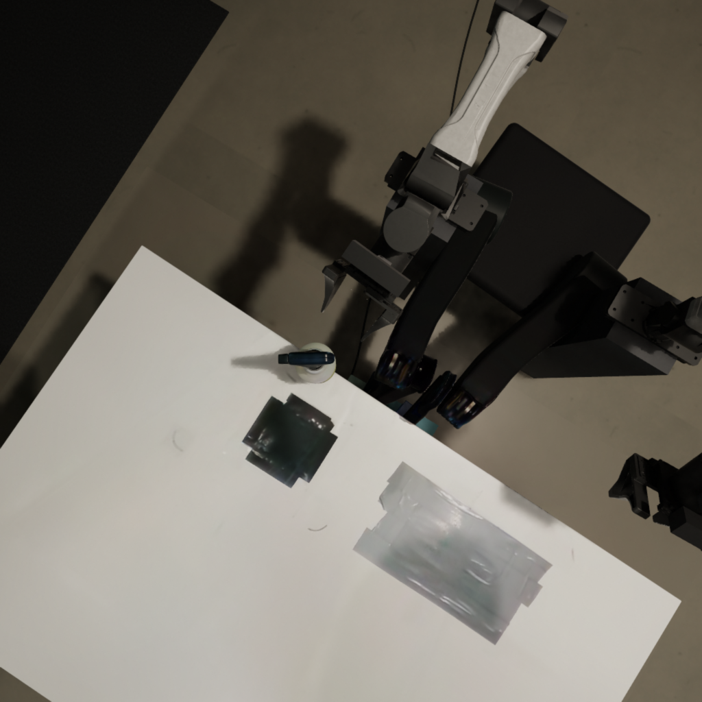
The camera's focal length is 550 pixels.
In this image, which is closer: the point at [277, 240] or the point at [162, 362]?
the point at [162, 362]

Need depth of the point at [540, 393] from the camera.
Its depth is about 1.817 m.

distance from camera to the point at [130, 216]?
Around 1.830 m.

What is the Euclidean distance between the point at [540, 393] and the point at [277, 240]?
That's roughly 1.009 m.

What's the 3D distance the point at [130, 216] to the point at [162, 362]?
It comes to 0.982 m.

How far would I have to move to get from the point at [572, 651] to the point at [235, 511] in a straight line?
approx 0.686 m

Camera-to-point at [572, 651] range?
Roughly 1.032 m.

